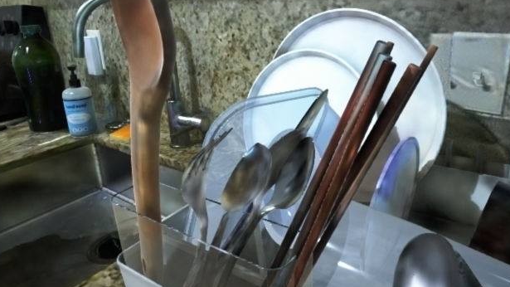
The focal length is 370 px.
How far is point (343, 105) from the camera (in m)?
0.481
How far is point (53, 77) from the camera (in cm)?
99.5
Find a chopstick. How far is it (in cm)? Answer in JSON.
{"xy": [298, 249], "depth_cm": 24.1}
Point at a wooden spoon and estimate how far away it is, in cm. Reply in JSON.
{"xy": [153, 62], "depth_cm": 24.0}
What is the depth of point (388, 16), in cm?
57.6
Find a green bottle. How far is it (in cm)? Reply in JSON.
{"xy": [45, 103], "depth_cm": 99.3}
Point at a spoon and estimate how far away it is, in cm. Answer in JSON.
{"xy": [289, 187], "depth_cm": 27.0}
